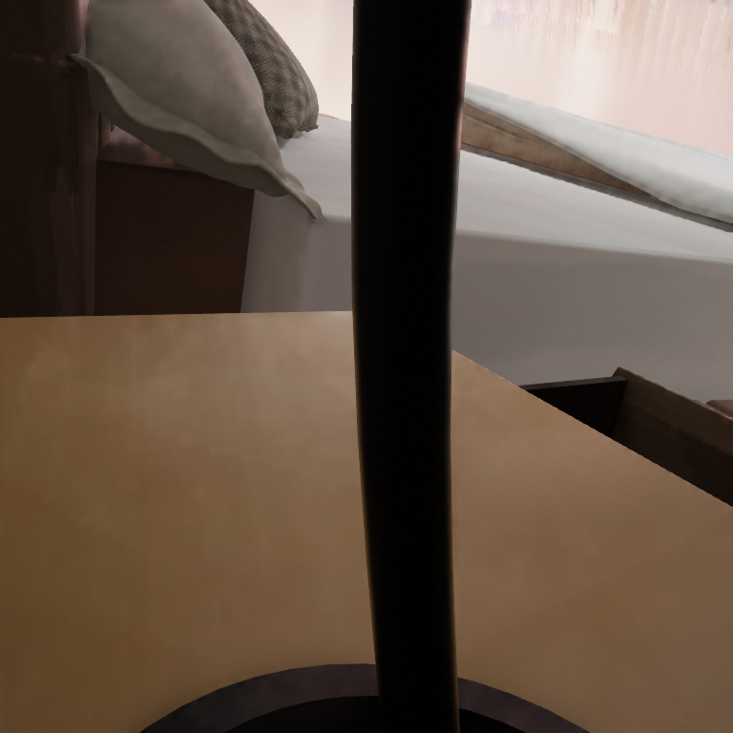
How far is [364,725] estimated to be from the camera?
204mm

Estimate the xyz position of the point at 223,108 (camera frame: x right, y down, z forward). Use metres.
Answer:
(-0.140, -0.253, 0.795)

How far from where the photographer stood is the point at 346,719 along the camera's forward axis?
20.3 cm

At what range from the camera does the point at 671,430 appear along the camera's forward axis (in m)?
0.712

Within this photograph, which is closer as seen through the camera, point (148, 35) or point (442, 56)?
point (442, 56)

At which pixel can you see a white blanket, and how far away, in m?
(695, 170), 1.581 m

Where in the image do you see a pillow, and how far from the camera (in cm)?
[191,81], 79.9 cm

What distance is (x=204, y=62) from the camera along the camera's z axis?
0.845 m

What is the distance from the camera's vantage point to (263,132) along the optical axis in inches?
31.95

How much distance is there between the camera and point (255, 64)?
4.282 ft

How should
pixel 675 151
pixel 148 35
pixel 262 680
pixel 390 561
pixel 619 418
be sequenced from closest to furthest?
pixel 390 561
pixel 262 680
pixel 619 418
pixel 148 35
pixel 675 151

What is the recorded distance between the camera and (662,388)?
2.398 ft

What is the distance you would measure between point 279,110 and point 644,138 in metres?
0.986

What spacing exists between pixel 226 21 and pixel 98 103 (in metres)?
0.587

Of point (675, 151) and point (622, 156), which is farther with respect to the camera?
point (675, 151)

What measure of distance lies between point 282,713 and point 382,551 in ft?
0.361

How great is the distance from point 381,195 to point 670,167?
1.607 meters

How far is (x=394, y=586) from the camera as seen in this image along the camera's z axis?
0.353 feet

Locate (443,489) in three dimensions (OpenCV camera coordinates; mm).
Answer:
(10, 16, 104)
